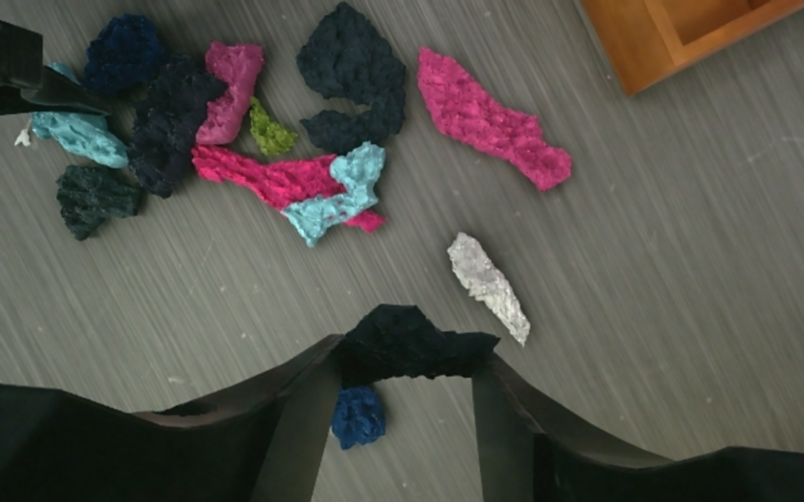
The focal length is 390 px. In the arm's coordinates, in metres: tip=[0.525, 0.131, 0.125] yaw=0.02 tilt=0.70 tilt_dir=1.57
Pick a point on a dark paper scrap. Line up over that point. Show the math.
Dark paper scrap: at (342, 58)
Where the gripper would land: (411, 285)
Gap right in the picture ≈ -0.053 m
Gap up in the picture ≈ 0.142 m
Picture right, in the arm's axes = (cos(yaw), sin(yaw)) = (cos(0.02), sin(0.02)) = (1.000, 0.020)
Picture up, in the arm's axes = (-sin(yaw), cos(yaw)) = (-0.020, 1.000)
Move = gap right × picture right + gap up × picture up = -0.053 × (1.000, 0.020) + 0.142 × (-0.020, 1.000) = (-0.056, 0.141) m
Target = tip + move = (0.525, 0.131) + (-0.056, 0.141) = (0.469, 0.272) m
Length of the move = √((-0.056)² + 0.141²) = 0.152 m
Lined up before the move (within 0.02 m)? 0.152 ≥ 0.02, so no
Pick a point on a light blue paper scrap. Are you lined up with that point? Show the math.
Light blue paper scrap: at (76, 133)
Where the gripper would land: (411, 285)
Gap right in the picture ≈ -0.213 m
Gap up in the picture ≈ 0.083 m
Picture right, in the arm's axes = (cos(yaw), sin(yaw)) = (cos(0.02), sin(0.02)) = (1.000, 0.020)
Picture up, in the arm's axes = (-sin(yaw), cos(yaw)) = (-0.020, 1.000)
Move = gap right × picture right + gap up × picture up = -0.213 × (1.000, 0.020) + 0.083 × (-0.020, 1.000) = (-0.215, 0.079) m
Target = tip + move = (0.525, 0.131) + (-0.215, 0.079) = (0.310, 0.210) m
Length of the move = √((-0.215)² + 0.079²) = 0.229 m
Lined up (within 0.02 m)? 0.229 ≥ 0.02, so no
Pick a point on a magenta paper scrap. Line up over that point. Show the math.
Magenta paper scrap: at (310, 182)
Where the gripper would land: (411, 285)
Gap right in the picture ≈ -0.067 m
Gap up in the picture ≈ 0.062 m
Picture right, in the arm's axes = (cos(yaw), sin(yaw)) = (cos(0.02), sin(0.02)) = (1.000, 0.020)
Picture up, in the arm's axes = (-sin(yaw), cos(yaw)) = (-0.020, 1.000)
Move = gap right × picture right + gap up × picture up = -0.067 × (1.000, 0.020) + 0.062 × (-0.020, 1.000) = (-0.068, 0.061) m
Target = tip + move = (0.525, 0.131) + (-0.068, 0.061) = (0.457, 0.192) m
Length of the move = √((-0.068)² + 0.061²) = 0.091 m
Lined up before the move (within 0.02 m)? 0.091 ≥ 0.02, so no
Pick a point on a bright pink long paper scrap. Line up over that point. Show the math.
Bright pink long paper scrap: at (446, 103)
Where the gripper would land: (411, 285)
Gap right in the picture ≈ 0.014 m
Gap up in the picture ≈ 0.117 m
Picture right, in the arm's axes = (cos(yaw), sin(yaw)) = (cos(0.02), sin(0.02)) = (1.000, 0.020)
Picture up, in the arm's axes = (-sin(yaw), cos(yaw)) = (-0.020, 1.000)
Move = gap right × picture right + gap up × picture up = 0.014 × (1.000, 0.020) + 0.117 × (-0.020, 1.000) = (0.012, 0.117) m
Target = tip + move = (0.525, 0.131) + (0.012, 0.117) = (0.537, 0.248) m
Length of the move = √(0.012² + 0.117²) = 0.118 m
Lined up before the move (within 0.02 m)? 0.118 ≥ 0.02, so no
